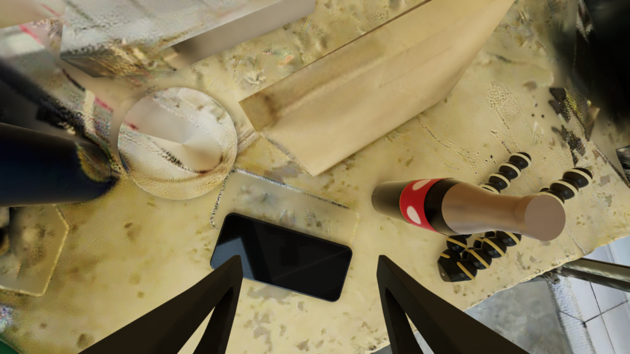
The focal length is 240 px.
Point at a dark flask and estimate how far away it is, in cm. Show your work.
Position in the image: (53, 163)
Endpoints: (55, 135), (55, 204)
Size in the image = 204 − 135 = 69 px
Actual size ≈ 7.3 cm
Depth = focal length × actual size / size in the image = 240 × 7.3 / 69 = 25.4 cm
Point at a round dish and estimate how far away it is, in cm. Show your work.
Position in the image: (175, 157)
Endpoints: (118, 143), (237, 143)
Size in the image = 237 − 118 = 119 px
Actual size ≈ 14.4 cm
Depth = focal length × actual size / size in the image = 240 × 14.4 / 119 = 29.0 cm
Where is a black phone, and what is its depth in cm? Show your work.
Position in the image: (326, 278)
Endpoints: (217, 238), (345, 276)
Size in the image = √((345 − 217)² + (276 − 238)²) = 134 px
Actual size ≈ 17.8 cm
Depth = focal length × actual size / size in the image = 240 × 17.8 / 134 = 31.9 cm
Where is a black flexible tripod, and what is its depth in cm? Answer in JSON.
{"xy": [467, 262], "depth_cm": 31.4}
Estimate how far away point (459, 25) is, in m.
0.18
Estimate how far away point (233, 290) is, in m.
0.11
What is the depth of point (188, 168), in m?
0.32
